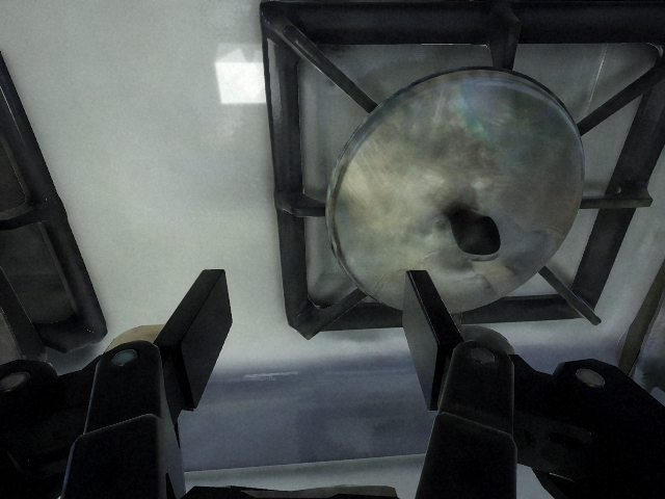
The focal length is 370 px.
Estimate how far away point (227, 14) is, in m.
0.201
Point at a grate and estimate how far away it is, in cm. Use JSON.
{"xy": [416, 22], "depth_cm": 20.2}
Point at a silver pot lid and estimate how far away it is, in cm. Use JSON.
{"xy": [446, 161], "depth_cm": 19.8}
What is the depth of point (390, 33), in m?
0.206
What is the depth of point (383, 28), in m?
0.203
